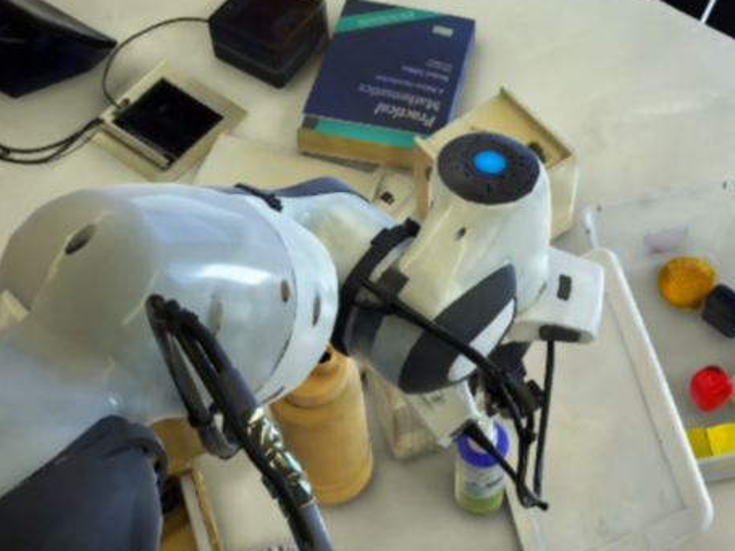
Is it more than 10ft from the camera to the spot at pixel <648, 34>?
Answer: No.
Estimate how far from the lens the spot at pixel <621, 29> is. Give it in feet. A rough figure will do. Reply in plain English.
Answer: Estimated at 5ft.
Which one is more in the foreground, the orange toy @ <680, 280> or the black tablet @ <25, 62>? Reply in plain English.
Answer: Going with the orange toy.
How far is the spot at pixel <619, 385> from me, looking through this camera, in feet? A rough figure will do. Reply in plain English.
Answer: Its depth is about 4ft.
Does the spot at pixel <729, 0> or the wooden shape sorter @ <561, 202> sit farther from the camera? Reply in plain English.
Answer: Looks like the spot at pixel <729, 0>.
